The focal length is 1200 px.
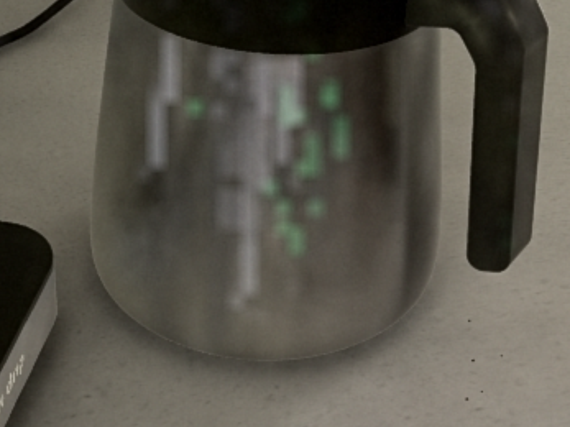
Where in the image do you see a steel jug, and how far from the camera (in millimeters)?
(329, 234), 465 millimeters

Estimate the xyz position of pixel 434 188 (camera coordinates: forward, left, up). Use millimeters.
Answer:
(503, -61, 11)

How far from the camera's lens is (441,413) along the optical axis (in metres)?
0.484

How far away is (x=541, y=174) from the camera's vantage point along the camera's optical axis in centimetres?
63.0

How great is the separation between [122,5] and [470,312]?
0.670 ft

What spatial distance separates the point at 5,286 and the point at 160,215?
0.067m

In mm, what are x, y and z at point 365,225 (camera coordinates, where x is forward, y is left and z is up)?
(471, -31, -5)

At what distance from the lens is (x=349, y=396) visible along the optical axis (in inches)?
19.22

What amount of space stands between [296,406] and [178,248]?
0.078 metres

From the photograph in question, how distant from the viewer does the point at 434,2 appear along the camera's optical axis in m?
0.425

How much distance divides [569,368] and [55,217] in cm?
24.4

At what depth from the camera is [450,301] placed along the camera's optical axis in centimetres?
54.1

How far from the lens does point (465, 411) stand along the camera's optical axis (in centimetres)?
48.6

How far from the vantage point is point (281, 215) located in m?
0.457

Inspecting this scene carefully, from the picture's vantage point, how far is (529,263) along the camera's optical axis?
22.33 inches
